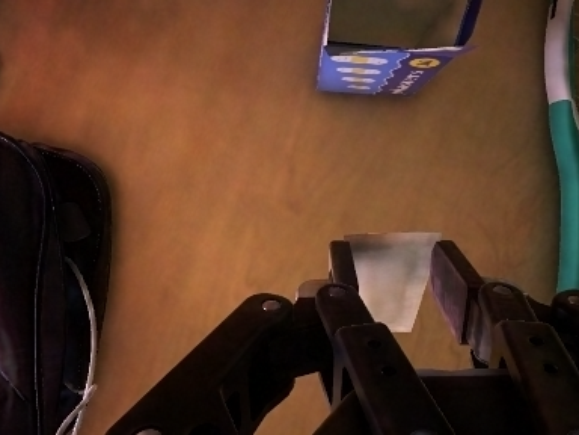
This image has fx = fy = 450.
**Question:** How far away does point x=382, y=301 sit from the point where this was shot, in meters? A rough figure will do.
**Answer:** Maybe 0.20 m.

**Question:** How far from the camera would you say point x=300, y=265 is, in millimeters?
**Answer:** 342 mm, roughly.

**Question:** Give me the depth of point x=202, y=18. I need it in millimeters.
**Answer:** I'd say 334 mm.

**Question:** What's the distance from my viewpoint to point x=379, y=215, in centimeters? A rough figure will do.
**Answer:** 34 cm, roughly.

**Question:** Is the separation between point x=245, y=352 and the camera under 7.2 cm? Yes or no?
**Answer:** No

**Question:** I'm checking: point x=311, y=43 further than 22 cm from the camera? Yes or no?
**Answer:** Yes

